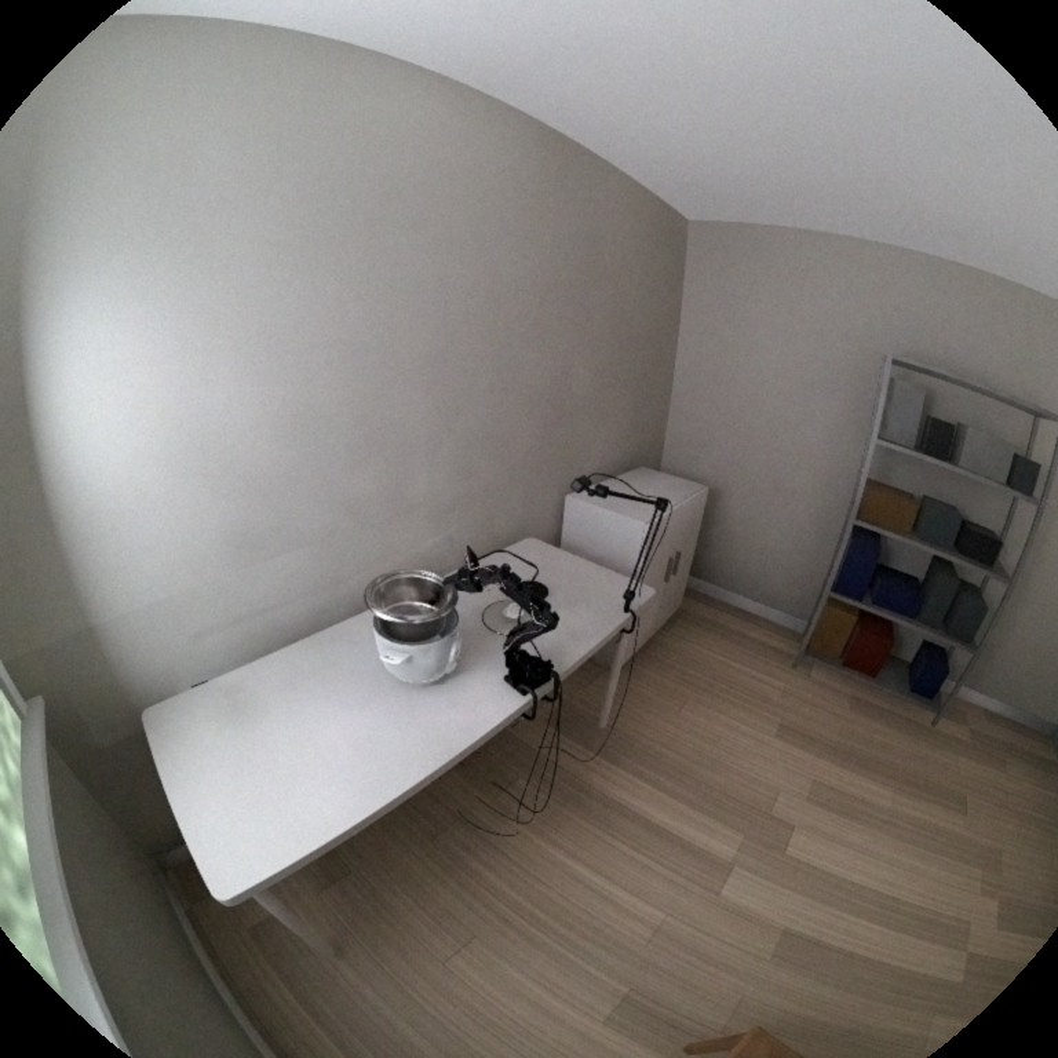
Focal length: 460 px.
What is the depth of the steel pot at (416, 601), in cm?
106.6
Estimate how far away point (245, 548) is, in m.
1.038
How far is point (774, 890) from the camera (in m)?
1.103
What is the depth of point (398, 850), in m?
1.273
